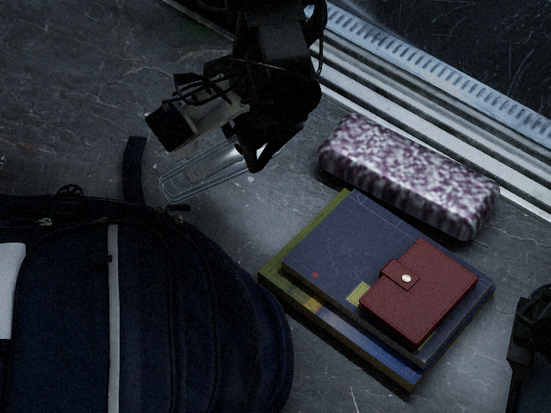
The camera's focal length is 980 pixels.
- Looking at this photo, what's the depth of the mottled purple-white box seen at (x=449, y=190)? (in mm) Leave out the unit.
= 1056
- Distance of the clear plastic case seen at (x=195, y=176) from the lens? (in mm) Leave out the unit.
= 1007
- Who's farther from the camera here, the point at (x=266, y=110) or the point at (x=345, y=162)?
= point at (x=345, y=162)
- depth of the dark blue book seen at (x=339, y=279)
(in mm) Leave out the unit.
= 1000
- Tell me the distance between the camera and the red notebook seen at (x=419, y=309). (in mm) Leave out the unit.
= 966
